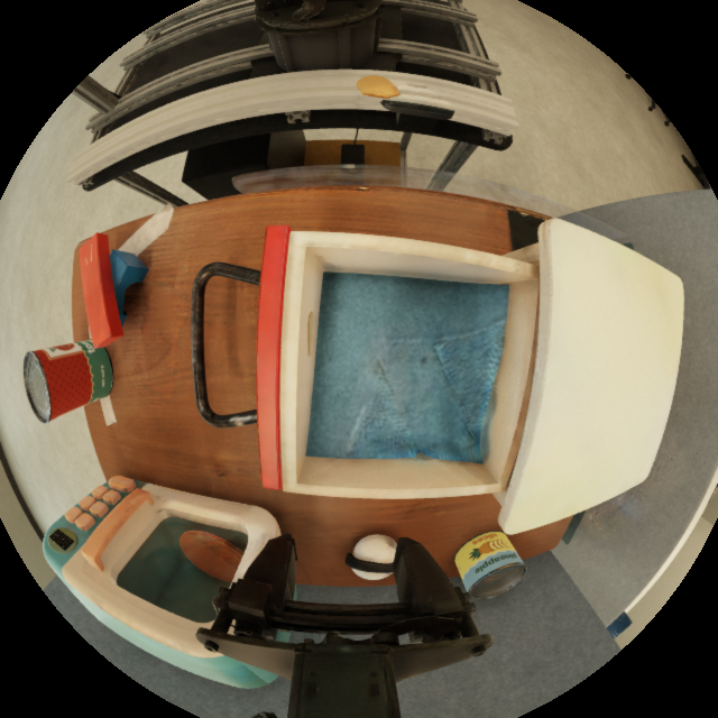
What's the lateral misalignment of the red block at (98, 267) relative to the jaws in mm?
189 millimetres left
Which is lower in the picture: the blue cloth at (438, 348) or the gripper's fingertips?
the gripper's fingertips
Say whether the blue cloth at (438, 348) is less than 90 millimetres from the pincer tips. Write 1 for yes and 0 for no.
0
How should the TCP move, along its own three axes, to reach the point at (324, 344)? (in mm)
13 millimetres left, 99 millimetres up, 46 millimetres forward
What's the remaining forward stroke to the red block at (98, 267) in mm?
23 millimetres
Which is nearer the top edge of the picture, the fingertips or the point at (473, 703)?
the fingertips
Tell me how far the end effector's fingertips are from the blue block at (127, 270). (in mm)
236 millimetres
